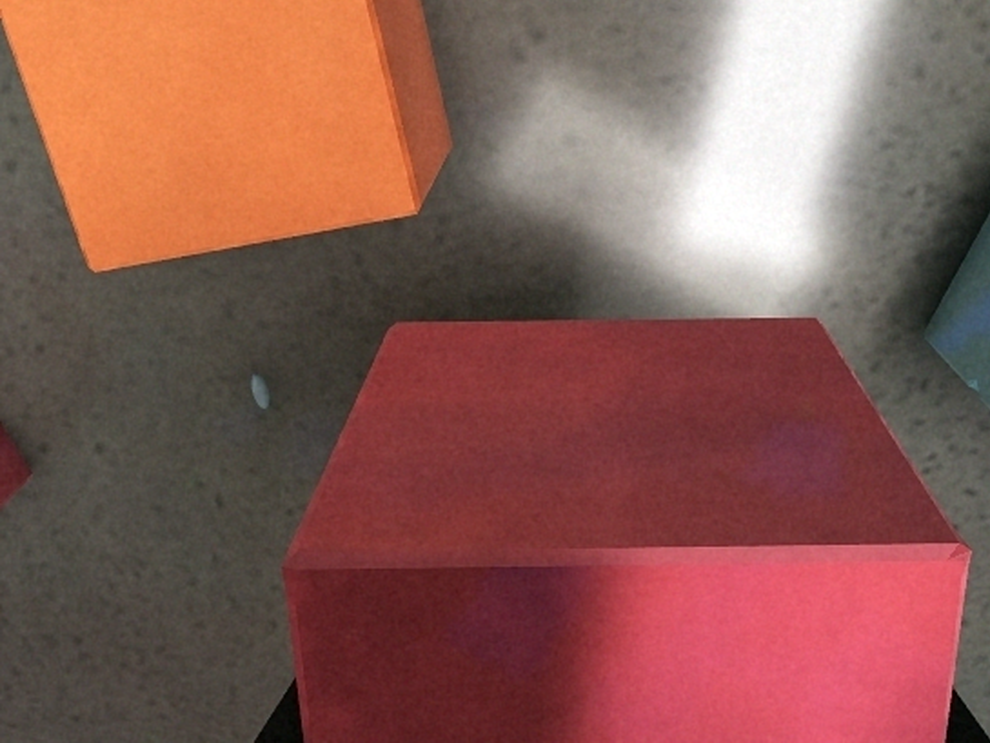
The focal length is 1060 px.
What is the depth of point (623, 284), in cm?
23.9
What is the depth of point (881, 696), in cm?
9.1
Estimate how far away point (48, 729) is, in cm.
27.6
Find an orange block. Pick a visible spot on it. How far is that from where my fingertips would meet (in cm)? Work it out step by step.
Where the fingertips would meet: at (614, 587), depth ≈ 12.1 cm
Orange block: at (275, 75), depth ≈ 16.6 cm
Forward = object depth - fingertip depth = 16.6 - 12.1 = 4.5 cm
Right of the fingertips ≈ -5.2 cm
Down from the fingertips ≈ -6.8 cm
Distance = √(forward² + right² + down²) = √(4.5² + (-5.2)² + (-6.8)²) = 9.7 cm
